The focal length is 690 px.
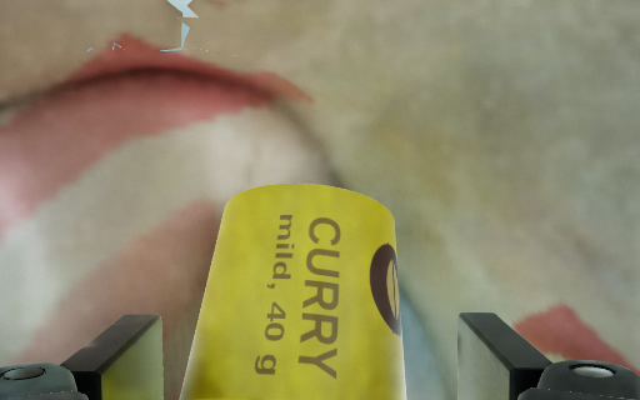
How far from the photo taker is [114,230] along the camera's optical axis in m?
0.158

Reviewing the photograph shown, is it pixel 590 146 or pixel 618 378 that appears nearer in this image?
pixel 618 378

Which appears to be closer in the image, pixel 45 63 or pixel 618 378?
pixel 618 378

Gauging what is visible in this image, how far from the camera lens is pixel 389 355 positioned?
125mm

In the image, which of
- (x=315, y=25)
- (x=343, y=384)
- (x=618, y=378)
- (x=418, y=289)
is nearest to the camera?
(x=618, y=378)

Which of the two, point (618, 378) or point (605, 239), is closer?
point (618, 378)

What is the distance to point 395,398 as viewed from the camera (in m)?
0.123

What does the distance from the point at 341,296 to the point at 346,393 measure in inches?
0.66

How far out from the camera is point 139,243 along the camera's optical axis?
6.26 inches

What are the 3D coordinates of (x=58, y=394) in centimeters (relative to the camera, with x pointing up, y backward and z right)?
(-1.8, -6.5, -2.5)

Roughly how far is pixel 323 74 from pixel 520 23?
0.168 ft

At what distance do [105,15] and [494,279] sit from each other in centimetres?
9.7

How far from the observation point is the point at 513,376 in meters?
0.094

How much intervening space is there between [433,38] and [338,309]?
0.170ft

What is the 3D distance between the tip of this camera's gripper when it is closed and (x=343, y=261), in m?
0.023

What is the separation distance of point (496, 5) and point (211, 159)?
0.080 metres

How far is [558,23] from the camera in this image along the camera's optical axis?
0.366 feet

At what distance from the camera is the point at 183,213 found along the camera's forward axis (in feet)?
0.534

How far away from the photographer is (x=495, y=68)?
123 mm

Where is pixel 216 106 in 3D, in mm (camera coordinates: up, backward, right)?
(23, -171, -25)

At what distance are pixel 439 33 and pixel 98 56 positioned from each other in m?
0.078

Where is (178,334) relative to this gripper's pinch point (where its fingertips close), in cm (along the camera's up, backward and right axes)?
(0.2, -2.2, -3.0)

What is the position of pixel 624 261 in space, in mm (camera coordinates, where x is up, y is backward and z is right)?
(-11, -119, 52)

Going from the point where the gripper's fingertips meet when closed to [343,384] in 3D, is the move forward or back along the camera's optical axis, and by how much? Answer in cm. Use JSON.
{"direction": "back", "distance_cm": 1.9}

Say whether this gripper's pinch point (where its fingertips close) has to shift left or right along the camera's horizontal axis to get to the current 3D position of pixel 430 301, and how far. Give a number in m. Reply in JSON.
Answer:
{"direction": "right", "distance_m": 0.029}

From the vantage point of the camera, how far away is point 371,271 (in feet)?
0.424

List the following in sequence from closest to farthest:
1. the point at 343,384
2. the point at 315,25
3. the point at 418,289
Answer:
the point at 343,384 < the point at 315,25 < the point at 418,289
